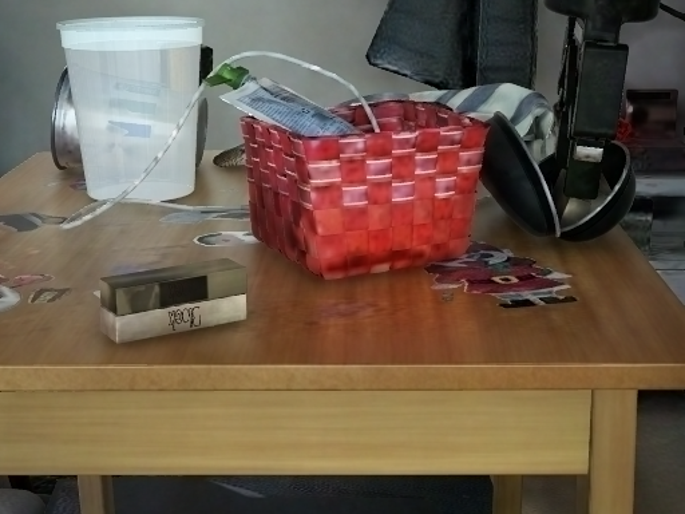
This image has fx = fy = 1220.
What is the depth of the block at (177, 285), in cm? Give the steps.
Real span ~ 7.8 cm
Opposite edges: (100, 298), (246, 274)
Span in pixels = sqrt((246 - 100)**2 + (298 - 274)**2) = 148 px
Distance from the camera = focal length * real span / span in pixels = 1220 * 7.8 / 148 = 64.3 cm
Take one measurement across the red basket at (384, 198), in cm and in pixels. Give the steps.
Real span ~ 15.6 cm
Opposite edges: (249, 201), (478, 176)
Span in pixels = sqrt((478 - 249)**2 + (201 - 176)**2) = 230 px
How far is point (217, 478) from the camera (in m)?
1.701
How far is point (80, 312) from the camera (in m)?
0.684
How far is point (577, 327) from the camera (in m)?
0.647
